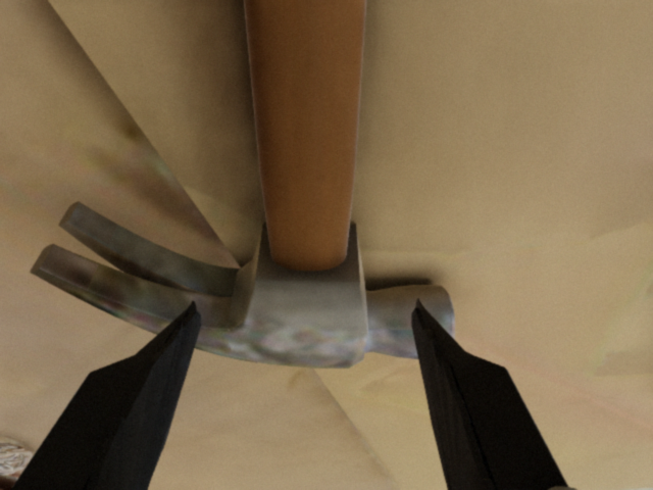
> Now determine: the point at column 440, row 246 or the point at column 333, row 219, which is farther from the camera? Return JSON.
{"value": "point at column 440, row 246"}
> how far the point at column 610, row 343 from the point at column 333, row 219
Answer in centimeters. Return JSON.
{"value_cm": 17.1}
> How far is the point at column 608, row 343 from where the picture was taken (centimeters)? Return JSON.
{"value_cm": 20.0}
